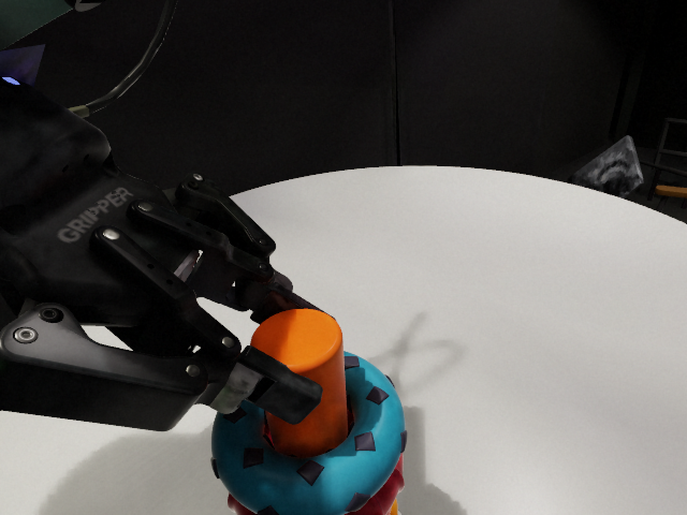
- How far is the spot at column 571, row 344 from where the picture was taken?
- Its depth is about 45.7 cm.
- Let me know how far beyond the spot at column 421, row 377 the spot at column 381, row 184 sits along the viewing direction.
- Close to 43.8 cm.
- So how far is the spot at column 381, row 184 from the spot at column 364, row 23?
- Around 124.9 cm, point to point.
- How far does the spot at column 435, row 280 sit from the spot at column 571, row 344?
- That's roughly 17.6 cm.
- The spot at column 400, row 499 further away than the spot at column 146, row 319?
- Yes.
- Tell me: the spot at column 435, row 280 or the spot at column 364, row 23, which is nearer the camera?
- That's the spot at column 435, row 280.
